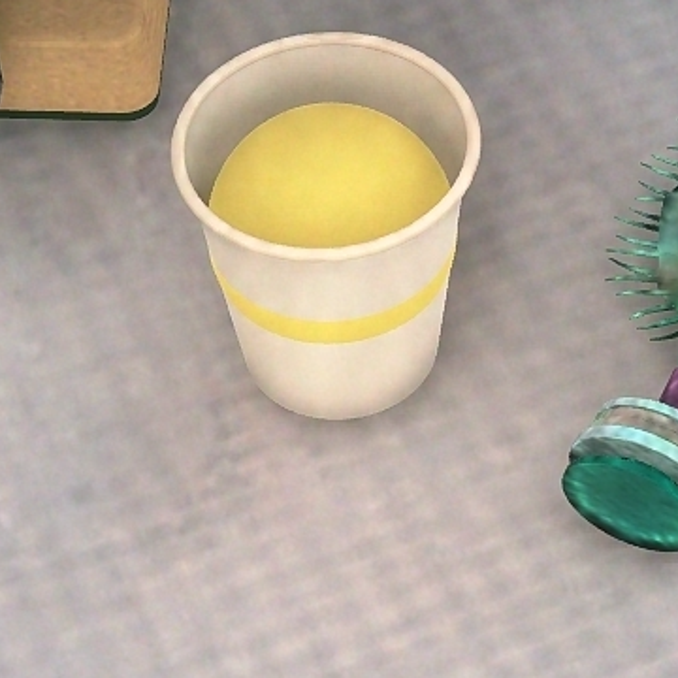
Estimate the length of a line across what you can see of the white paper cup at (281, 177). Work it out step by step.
True size ≈ 6.9 cm
Endpoints: (173, 177), (472, 177)
Size in pixels = 472 − 173 = 299 px
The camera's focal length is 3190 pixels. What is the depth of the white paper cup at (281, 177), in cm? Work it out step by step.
Distance from the camera = focal length × true size / size in pixels = 3190 × 6.9 / 299 = 73.6 cm
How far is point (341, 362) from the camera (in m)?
0.766
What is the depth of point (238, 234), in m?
0.727
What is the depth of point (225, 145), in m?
0.773
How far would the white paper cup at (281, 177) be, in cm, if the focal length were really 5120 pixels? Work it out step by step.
Distance from the camera = focal length × true size / size in pixels = 5120 × 6.9 / 299 = 118.2 cm
